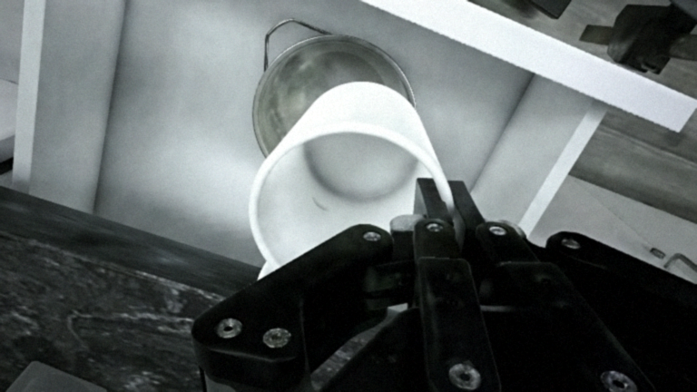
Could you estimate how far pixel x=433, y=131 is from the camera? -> Around 38.7 cm.
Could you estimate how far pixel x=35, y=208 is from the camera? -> Around 25.5 cm.
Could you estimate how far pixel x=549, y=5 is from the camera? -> Around 88.6 cm.
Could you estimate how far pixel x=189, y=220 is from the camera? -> Around 42.7 cm.
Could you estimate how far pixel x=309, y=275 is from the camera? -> Around 10.4 cm.
